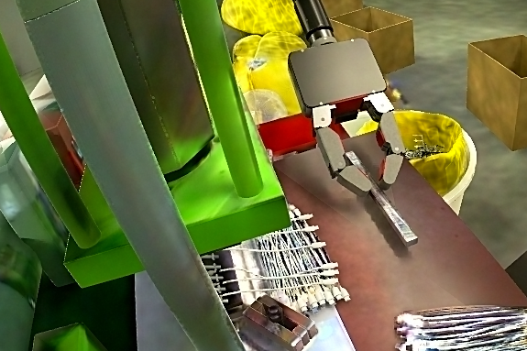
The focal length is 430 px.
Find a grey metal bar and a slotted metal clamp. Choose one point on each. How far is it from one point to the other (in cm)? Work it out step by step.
Grey metal bar: at (389, 211), depth ≈ 61.9 cm
Slotted metal clamp: at (272, 305), depth ≈ 51.1 cm
Gap across the image ≈ 19.6 cm
Depth gap = 61.9 − 51.1 = 10.8 cm
Straight-line distance = √(gap across the image² + depth gap²) = √(19.6² + 10.8²) = 22.4 cm
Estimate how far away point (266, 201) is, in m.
0.387
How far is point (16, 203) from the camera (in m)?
0.605
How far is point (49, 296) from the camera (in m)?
0.713
